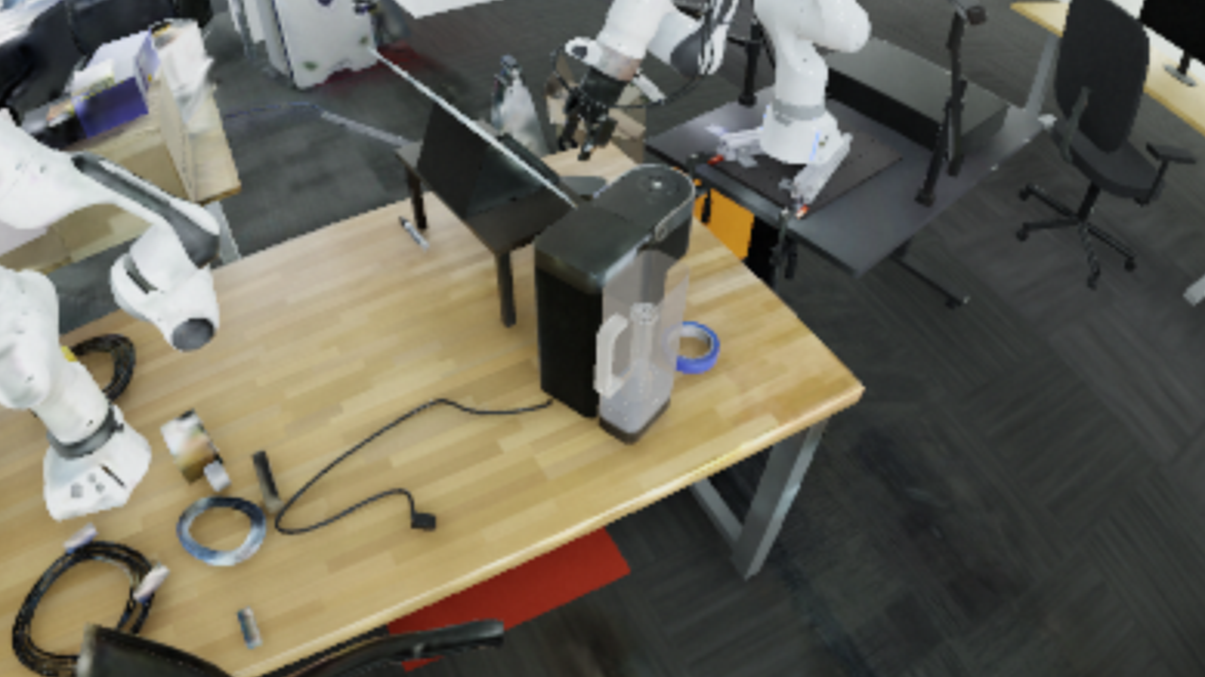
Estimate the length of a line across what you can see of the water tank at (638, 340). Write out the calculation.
Physical size: about 28.1 cm
Edge pixels: (625, 432), (651, 250)
Size in pixels = sqrt((651 - 625)^2 + (432 - 250)^2) = 184 px
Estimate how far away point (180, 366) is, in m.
1.36
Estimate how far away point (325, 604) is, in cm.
103.7
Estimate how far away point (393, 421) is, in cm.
122.2
